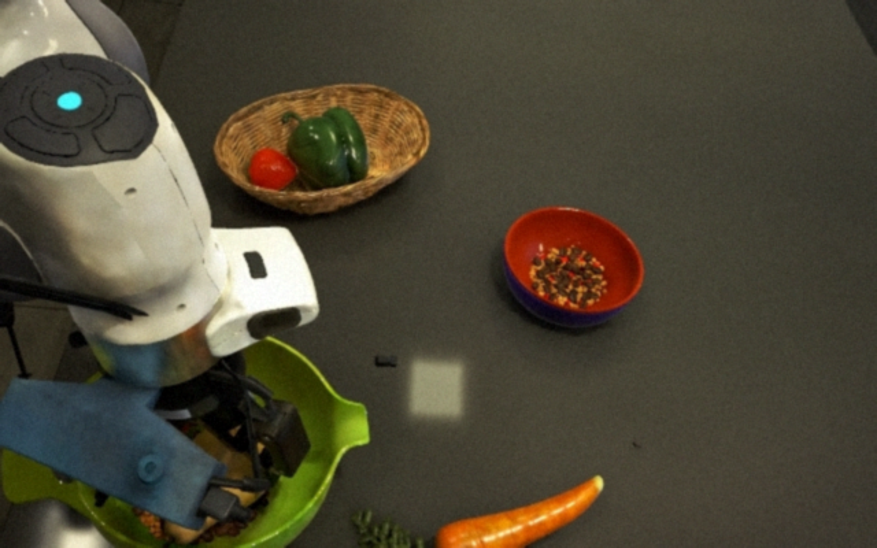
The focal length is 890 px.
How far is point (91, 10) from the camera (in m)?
0.49
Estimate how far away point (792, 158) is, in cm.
109.7
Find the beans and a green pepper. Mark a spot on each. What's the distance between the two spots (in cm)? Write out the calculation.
Beans: pixel (573, 296), depth: about 87.3 cm
Green pepper: pixel (332, 151), depth: about 86.5 cm
Difference in the image plane: about 27.4 cm
Depth difference = 87.3 - 86.5 = 0.8 cm
Total distance = sqrt(difference in the image plane^2 + depth difference^2) = sqrt(27.4^2 + 0.8^2) = 27.4 cm
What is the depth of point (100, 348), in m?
0.48
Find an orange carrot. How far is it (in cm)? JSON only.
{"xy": [517, 524], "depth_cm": 66.4}
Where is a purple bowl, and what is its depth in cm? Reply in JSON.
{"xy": [520, 292], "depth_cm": 83.6}
